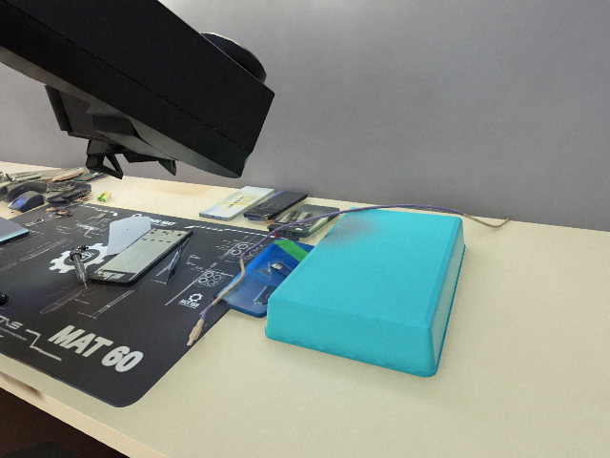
Quick check: width of the turquoise box @ column 364, row 276? About 0.176 metres
depth from camera for the white phone @ column 240, row 205 About 0.735 metres
Looking at this photo, what's the depth of the turquoise box @ column 364, row 276? About 0.415 metres
